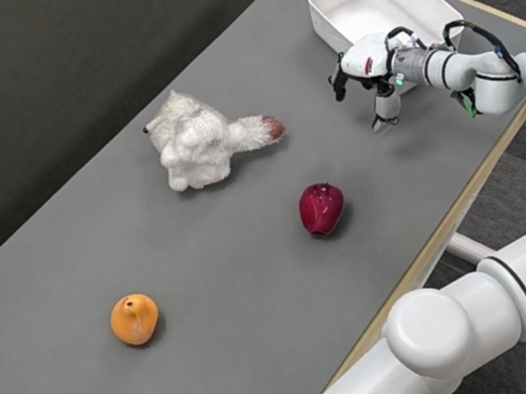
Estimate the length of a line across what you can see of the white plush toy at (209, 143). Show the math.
Physical size ≈ 14.0 cm
Edges: (198, 188), (219, 110)
Apparent size = √((219 − 198)² + (188 − 110)²) = 81 px
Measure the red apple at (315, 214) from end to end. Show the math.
Physical size ≈ 8.7 cm
Edges: (307, 232), (331, 184)
Apparent size = √((331 − 307)² + (232 − 184)²) = 54 px
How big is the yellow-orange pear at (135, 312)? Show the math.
Physical size ≈ 7.3 cm
Edges: (126, 342), (141, 294)
Apparent size = √((141 − 126)² + (342 − 294)²) = 50 px
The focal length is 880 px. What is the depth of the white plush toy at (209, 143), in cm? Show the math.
Distance = focal length × physical size ÷ apparent size = 880 × 14.0 ÷ 81 = 152.1 cm
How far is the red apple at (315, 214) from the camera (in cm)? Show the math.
Distance = focal length × physical size ÷ apparent size = 880 × 8.7 ÷ 54 = 141.8 cm
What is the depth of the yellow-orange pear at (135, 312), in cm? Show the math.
Distance = focal length × physical size ÷ apparent size = 880 × 7.3 ÷ 50 = 128.5 cm
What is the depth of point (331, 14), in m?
1.816
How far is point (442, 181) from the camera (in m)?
1.533
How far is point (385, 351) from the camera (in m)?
0.867
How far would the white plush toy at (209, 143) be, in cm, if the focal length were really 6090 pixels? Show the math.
Distance = focal length × physical size ÷ apparent size = 6090 × 14.0 ÷ 81 = 1052.6 cm
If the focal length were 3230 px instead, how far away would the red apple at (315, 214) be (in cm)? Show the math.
Distance = focal length × physical size ÷ apparent size = 3230 × 8.7 ÷ 54 = 520.4 cm
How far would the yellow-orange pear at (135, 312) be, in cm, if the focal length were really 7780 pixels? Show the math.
Distance = focal length × physical size ÷ apparent size = 7780 × 7.3 ÷ 50 = 1135.9 cm
